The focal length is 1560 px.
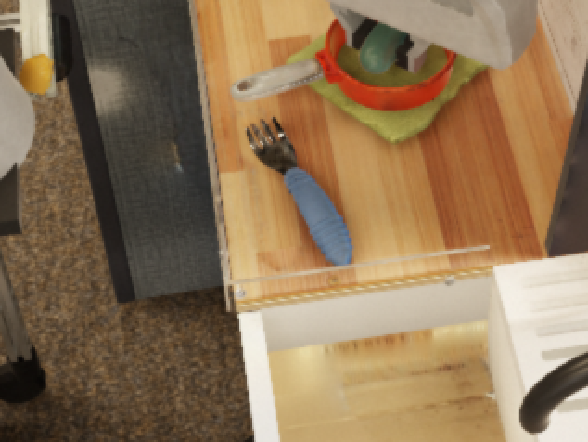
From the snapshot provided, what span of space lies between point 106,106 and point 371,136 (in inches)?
16.87

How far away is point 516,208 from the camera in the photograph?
1.003 meters

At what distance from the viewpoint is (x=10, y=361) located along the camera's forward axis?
4.904 ft

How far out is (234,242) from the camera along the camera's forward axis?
0.998m

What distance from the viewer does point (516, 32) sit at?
943 mm

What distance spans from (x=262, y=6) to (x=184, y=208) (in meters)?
0.435

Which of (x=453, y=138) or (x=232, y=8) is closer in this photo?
(x=453, y=138)

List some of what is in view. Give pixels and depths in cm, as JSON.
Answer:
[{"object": "green cloth", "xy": [392, 127], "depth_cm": 103.8}, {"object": "red pot", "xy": [332, 75], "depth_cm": 103.5}, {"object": "fork", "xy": [340, 249], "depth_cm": 97.6}]

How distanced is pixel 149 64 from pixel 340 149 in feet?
1.264

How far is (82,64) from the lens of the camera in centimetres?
136.4

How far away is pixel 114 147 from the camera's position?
1.451 m

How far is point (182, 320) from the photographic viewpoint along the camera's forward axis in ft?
5.255

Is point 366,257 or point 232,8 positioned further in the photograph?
point 232,8

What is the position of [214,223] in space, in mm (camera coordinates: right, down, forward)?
(-79, 3, 1552)

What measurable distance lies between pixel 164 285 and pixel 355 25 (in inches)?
24.79

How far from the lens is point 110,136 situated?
4.722ft

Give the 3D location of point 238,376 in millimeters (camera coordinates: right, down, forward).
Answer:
(-55, 153, 1558)
